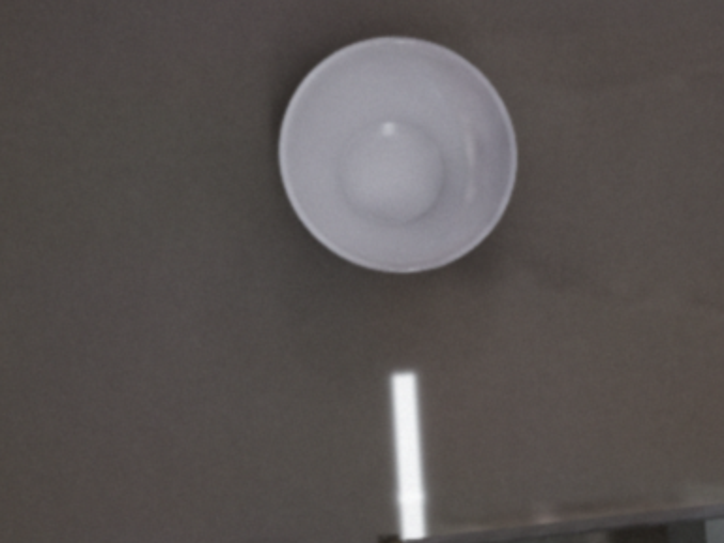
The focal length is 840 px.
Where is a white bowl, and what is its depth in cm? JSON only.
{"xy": [420, 183], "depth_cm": 51.6}
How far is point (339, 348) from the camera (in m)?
0.511
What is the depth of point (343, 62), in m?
0.459
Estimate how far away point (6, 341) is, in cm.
48.1
